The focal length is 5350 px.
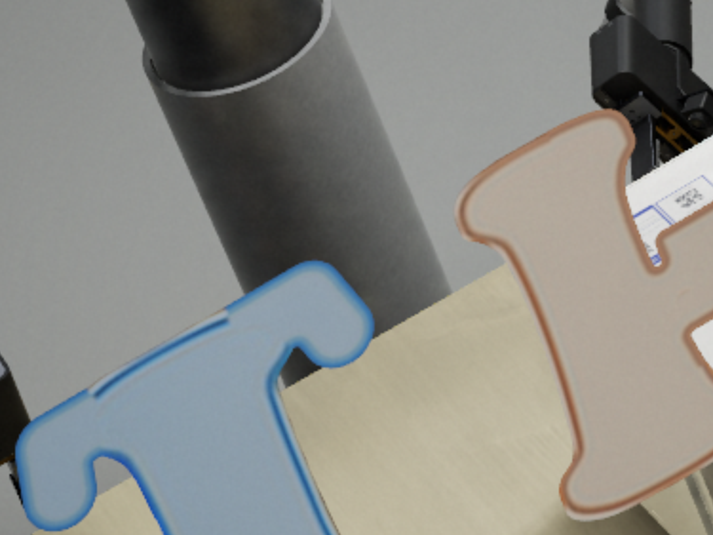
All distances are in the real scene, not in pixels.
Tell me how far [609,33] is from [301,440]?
0.434 m

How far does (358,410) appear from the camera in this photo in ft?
14.619

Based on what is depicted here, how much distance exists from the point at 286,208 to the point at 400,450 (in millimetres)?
447

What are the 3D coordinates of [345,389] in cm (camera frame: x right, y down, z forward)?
(-1.0, 10.2, 448.3)

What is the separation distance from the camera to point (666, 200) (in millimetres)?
4116

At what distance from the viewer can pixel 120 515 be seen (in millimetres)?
4453

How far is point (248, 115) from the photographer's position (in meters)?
4.719

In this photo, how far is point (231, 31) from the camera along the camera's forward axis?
467.6 cm

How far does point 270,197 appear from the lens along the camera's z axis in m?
4.777

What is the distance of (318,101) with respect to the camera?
15.548 ft

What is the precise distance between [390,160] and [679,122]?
1.916ft

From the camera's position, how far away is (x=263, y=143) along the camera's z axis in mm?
4739

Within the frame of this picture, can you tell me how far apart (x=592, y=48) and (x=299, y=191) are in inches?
20.20

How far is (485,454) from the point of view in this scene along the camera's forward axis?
436.0cm

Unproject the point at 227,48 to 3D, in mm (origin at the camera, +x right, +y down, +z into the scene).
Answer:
(-113, -191, 4686)

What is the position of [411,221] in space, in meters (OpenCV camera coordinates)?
(0.050, -0.042, 4.879)
